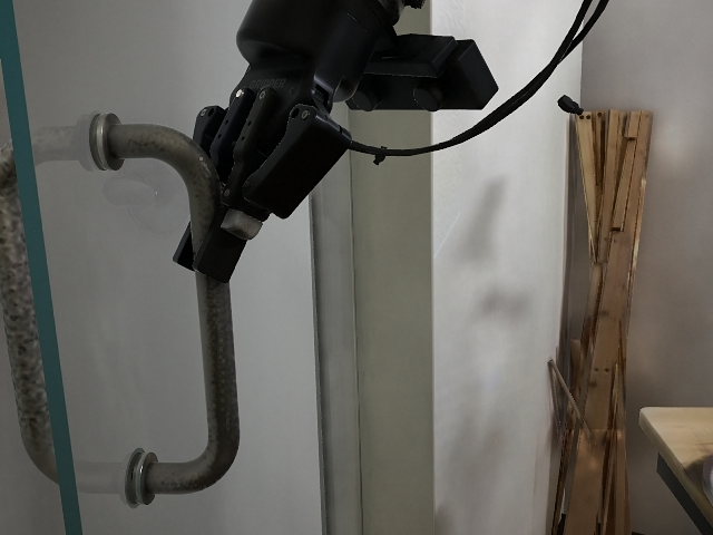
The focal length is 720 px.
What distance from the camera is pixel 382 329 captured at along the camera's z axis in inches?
42.84

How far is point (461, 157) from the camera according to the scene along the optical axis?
3.534ft

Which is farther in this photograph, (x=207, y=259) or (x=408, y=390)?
(x=408, y=390)

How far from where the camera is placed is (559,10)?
1439 millimetres

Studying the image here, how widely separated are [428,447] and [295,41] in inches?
32.36

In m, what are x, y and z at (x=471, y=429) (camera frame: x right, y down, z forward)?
(0.195, 0.274, 1.221)

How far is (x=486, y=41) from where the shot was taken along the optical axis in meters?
1.119

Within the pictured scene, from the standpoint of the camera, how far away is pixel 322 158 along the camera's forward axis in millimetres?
369

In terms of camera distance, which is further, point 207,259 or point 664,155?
point 664,155

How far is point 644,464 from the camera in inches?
68.51

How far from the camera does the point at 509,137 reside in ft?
4.107

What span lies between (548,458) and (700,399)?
1.201 ft

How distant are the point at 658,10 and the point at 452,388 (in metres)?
0.959

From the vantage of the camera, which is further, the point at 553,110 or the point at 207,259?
the point at 553,110

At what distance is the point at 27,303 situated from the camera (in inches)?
16.38

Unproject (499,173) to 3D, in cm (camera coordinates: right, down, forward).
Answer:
(24.3, -16.0, 122.5)

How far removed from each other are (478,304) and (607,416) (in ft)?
2.055

